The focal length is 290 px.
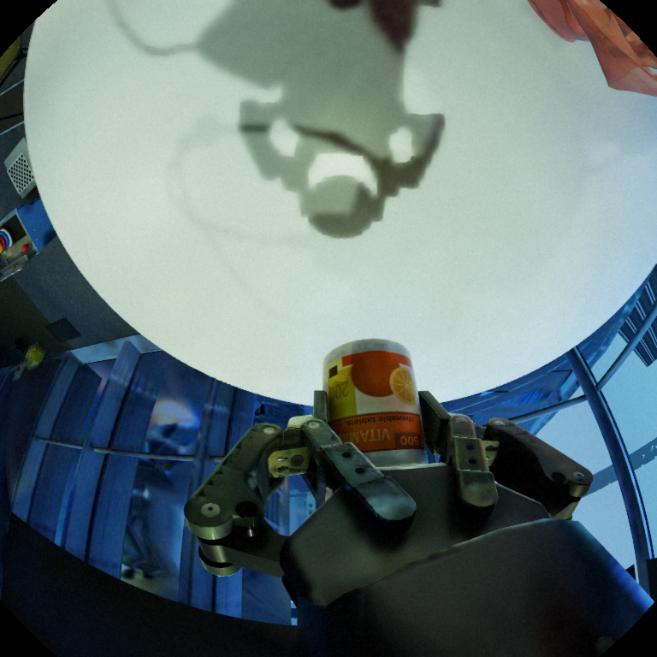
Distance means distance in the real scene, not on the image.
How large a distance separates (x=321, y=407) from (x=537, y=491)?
104 mm

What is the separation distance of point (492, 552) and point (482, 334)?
0.420 meters

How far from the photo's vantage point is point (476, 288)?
0.329m

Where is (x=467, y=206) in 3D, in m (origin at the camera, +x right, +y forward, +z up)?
(0.136, 0.248, 0.119)

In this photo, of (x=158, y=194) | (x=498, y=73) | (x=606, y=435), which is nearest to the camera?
(x=498, y=73)

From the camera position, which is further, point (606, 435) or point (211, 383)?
point (211, 383)

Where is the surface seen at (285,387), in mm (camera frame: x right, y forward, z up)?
(-74, 492, -100)

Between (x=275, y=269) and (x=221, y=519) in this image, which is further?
(x=275, y=269)

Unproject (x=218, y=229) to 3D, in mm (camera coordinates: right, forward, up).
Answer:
(-109, 266, 98)

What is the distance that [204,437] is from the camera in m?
1.256

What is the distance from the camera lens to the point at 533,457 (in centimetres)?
8.9

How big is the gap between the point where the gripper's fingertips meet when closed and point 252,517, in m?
0.113

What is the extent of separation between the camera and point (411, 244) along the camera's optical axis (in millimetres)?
284

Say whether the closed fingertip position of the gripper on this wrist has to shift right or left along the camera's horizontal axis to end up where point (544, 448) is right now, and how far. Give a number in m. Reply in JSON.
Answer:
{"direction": "right", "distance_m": 0.064}

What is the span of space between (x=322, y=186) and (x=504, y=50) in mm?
209

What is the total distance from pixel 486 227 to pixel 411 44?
0.633 ft

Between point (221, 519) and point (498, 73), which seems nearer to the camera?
point (221, 519)

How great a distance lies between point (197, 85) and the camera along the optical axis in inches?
6.28

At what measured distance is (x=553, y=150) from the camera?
189 mm

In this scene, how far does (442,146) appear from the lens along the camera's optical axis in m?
0.205

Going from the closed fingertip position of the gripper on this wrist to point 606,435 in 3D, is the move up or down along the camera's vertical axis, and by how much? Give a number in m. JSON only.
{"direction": "down", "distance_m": 0.410}

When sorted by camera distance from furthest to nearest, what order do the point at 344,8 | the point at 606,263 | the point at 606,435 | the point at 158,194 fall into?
the point at 606,435 > the point at 606,263 > the point at 158,194 > the point at 344,8

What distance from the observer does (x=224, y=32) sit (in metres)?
0.128

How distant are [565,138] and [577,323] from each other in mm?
338

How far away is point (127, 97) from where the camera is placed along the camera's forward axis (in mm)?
152

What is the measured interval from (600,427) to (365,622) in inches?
57.96

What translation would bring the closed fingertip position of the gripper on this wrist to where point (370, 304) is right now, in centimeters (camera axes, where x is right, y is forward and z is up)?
(2.6, 18.1, 7.3)
